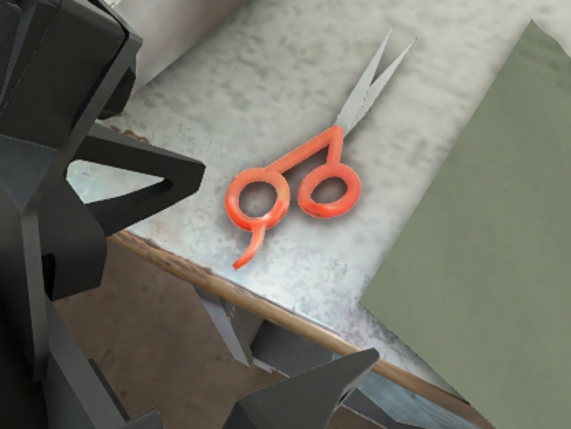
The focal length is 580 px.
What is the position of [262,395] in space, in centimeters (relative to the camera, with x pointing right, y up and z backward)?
(-0.5, -4.1, -13.1)

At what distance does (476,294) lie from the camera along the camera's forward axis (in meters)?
0.319

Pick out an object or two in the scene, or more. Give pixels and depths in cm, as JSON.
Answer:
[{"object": "scissors", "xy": [367, 92], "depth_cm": 36.6}]

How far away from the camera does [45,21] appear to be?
8.5 centimetres

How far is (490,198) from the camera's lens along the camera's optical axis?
1.111 ft

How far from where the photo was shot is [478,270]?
323 millimetres

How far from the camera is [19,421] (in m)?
0.127

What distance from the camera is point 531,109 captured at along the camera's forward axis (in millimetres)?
361

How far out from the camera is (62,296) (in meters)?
0.151

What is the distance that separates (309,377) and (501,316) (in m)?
0.196

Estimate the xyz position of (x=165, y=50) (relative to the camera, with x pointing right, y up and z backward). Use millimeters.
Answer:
(-76, 102, -367)

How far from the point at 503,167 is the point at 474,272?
68 millimetres

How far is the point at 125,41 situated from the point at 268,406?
81mm

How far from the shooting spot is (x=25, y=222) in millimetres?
107
